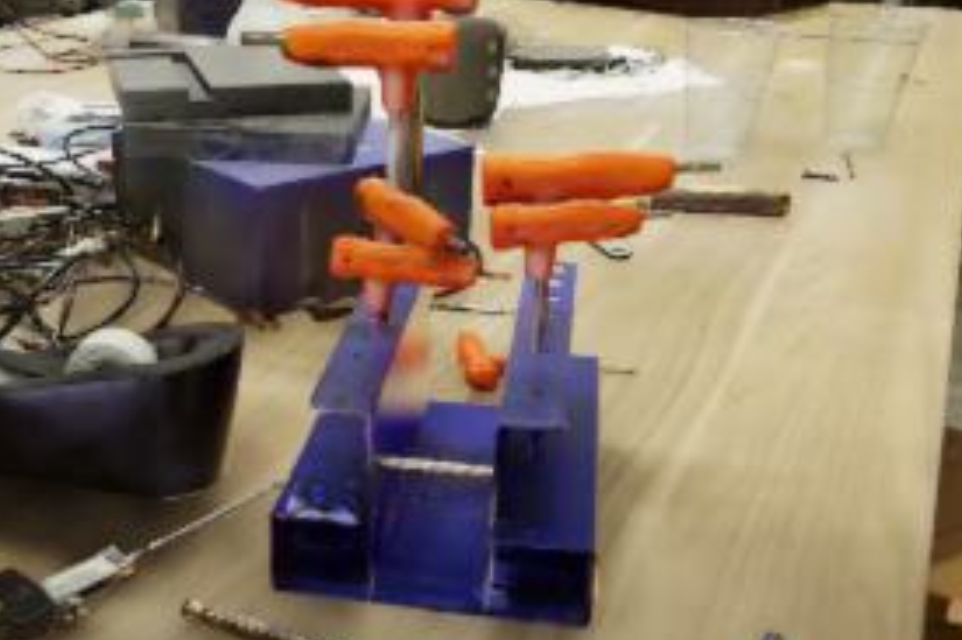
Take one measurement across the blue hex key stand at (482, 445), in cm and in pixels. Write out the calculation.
True span ≈ 12.6 cm
Endpoints: (301, 445), (597, 445)
Apparent span = 597 - 301 = 296 px
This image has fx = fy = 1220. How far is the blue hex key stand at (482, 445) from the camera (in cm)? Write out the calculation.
Depth = focal length × true span / apparent span = 1220 × 12.6 / 296 = 51.9 cm
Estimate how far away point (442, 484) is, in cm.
56.1
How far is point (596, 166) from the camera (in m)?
0.467
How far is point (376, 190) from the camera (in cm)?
49.4
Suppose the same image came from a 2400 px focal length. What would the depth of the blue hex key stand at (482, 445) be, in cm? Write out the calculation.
Depth = focal length × true span / apparent span = 2400 × 12.6 / 296 = 102.2 cm
